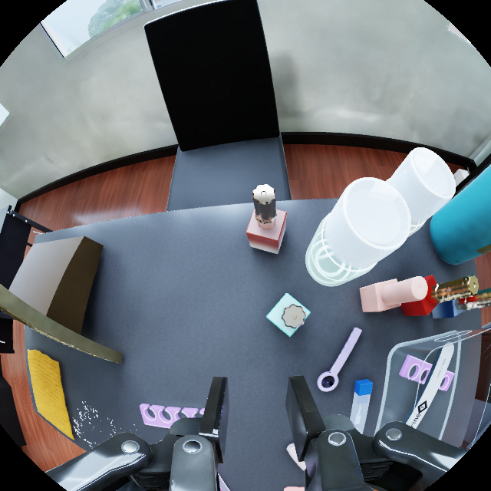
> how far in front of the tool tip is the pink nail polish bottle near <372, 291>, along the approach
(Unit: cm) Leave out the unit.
7.7
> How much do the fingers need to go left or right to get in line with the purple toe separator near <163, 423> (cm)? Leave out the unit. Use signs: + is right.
-9.9
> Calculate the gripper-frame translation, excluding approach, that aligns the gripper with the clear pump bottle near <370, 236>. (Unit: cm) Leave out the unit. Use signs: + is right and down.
(5.6, -7.5)
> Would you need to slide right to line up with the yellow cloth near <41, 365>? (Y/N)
N.
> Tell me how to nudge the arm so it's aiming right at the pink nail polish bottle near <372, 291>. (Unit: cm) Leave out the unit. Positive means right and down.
(10.8, -2.8)
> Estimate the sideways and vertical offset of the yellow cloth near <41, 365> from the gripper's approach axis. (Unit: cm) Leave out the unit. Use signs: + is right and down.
(-37.1, 14.6)
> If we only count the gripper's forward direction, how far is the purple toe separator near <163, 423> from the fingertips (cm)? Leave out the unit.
7.5
